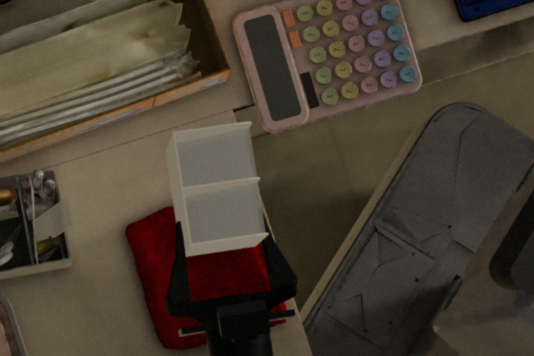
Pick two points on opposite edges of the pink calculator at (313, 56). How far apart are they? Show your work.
Real size: about 16.6 cm
Edges: (246, 76), (407, 29)
Apparent size = sqrt((407 - 246)^2 + (76 - 29)^2) = 168 px
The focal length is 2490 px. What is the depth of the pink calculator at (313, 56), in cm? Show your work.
Distance from the camera = focal length * real size / apparent size = 2490 * 16.6 / 168 = 246.0 cm
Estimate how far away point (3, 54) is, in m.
2.33
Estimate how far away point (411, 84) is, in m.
2.48
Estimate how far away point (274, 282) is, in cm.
223.1
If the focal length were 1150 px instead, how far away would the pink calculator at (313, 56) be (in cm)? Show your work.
Distance from the camera = focal length * real size / apparent size = 1150 * 16.6 / 168 = 113.6 cm
